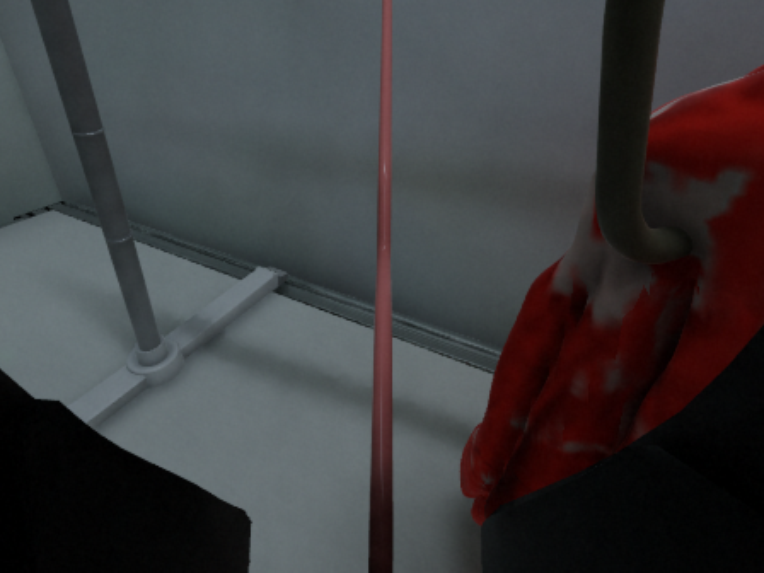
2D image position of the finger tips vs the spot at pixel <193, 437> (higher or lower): lower
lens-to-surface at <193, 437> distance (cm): 39
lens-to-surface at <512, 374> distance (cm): 15
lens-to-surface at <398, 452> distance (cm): 37
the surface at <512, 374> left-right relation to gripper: right
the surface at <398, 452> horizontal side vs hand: right
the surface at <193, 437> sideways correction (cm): 15 to the left
